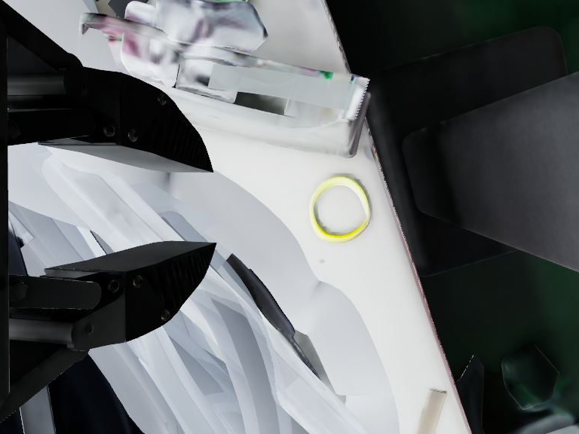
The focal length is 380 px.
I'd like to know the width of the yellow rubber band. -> about 57 millimeters
